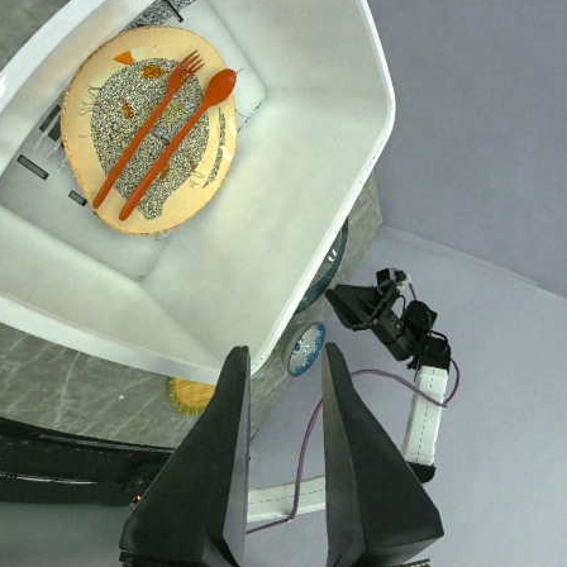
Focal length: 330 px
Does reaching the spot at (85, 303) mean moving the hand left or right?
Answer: left
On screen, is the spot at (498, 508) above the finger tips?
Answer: no
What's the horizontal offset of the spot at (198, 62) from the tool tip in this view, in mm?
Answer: left 78
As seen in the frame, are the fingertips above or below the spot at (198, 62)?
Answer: below
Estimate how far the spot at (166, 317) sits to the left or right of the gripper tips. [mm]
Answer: left 104
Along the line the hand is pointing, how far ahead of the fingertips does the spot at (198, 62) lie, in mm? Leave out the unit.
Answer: 257
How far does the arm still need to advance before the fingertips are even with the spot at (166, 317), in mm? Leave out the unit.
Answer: 143
